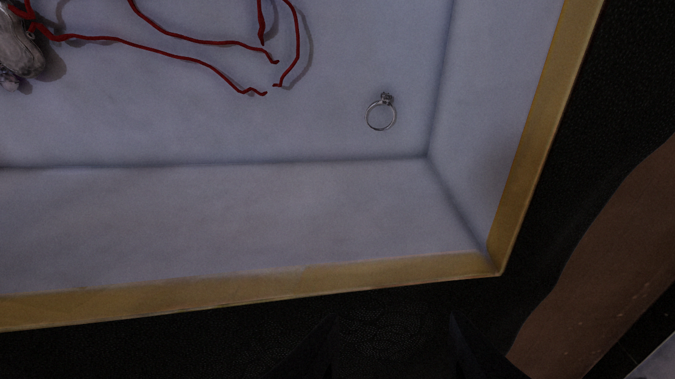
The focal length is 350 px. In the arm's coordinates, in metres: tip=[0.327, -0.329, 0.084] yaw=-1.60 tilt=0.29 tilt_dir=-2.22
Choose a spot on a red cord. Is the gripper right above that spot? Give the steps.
Red cord: at (36, 25)
Spot straight below the gripper: (344, 146)
Gap right in the image ≈ -0.132 m
Gap up in the image ≈ 0.074 m
Image right, in the arm's axes = (cos(yaw), sin(yaw)) = (cos(-1.60), sin(-1.60)) = (-0.029, -1.000)
Image up, in the arm's axes = (-sin(yaw), cos(yaw)) = (1.000, -0.029)
Move = gap right × image right + gap up × image up = -0.132 × (-0.029, -1.000) + 0.074 × (1.000, -0.029) = (0.078, 0.130) m
New position = tip + move = (0.327, -0.329) + (0.078, 0.130) = (0.405, -0.199) m
Distance to move = √(0.078² + 0.130²) = 0.152 m
Lined up (within 0.02 m)? 0.152 ≥ 0.02, so no
